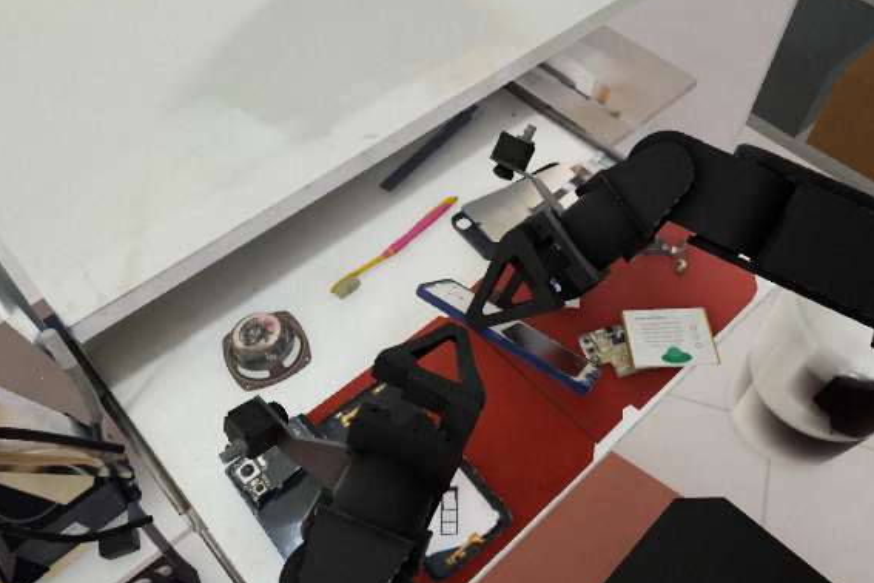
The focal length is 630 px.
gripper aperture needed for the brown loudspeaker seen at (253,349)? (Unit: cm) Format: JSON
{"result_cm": 7.9}
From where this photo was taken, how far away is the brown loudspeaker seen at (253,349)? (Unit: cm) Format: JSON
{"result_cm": 58.1}
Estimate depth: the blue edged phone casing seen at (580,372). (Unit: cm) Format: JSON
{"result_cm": 50.9}
